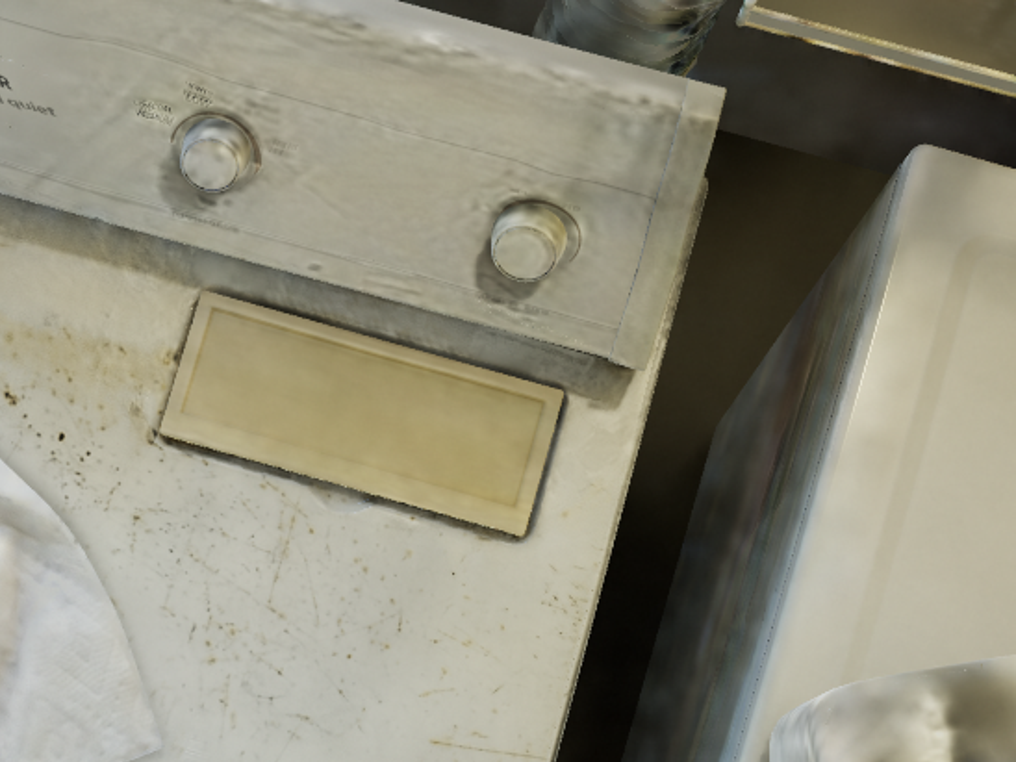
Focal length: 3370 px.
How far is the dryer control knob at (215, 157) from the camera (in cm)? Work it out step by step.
Actual span: about 4.1 cm
Opposite edges: (215, 118), (215, 192)
Span in pixels = 192 - 118 = 74 px
Depth = focal length * actual span / span in pixels = 3370 * 4.1 / 74 = 186.7 cm
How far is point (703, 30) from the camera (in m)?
2.074
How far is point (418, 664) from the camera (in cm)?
193.6
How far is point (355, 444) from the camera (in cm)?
195.4
